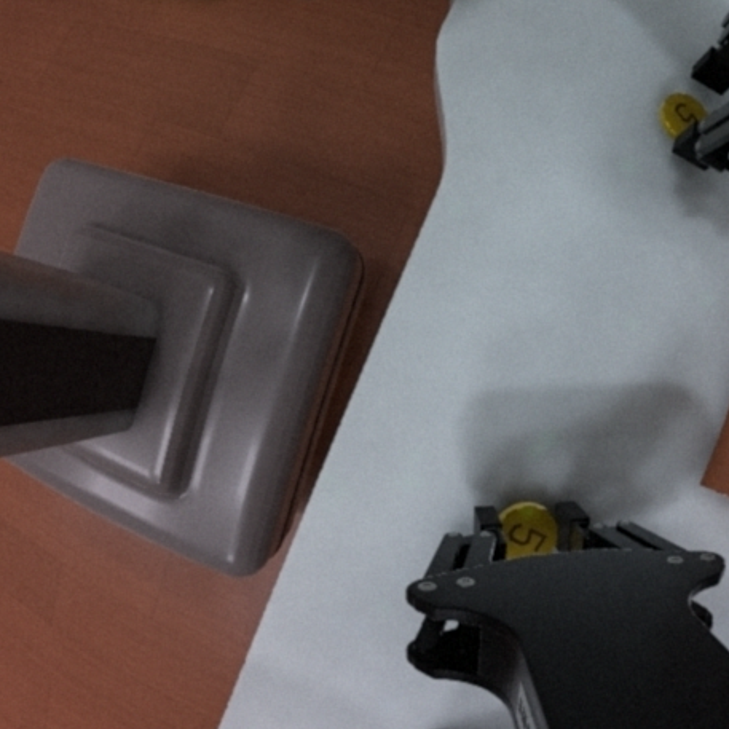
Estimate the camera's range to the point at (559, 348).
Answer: Around 19 centimetres.
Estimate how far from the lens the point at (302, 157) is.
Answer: Around 95 centimetres.
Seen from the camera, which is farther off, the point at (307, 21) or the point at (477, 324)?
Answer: The point at (307, 21).
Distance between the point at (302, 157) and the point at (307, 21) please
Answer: Around 34 centimetres.
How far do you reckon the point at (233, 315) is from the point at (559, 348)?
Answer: Around 50 centimetres.
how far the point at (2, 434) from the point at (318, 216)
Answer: Around 71 centimetres.
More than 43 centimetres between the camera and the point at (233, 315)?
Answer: Yes.
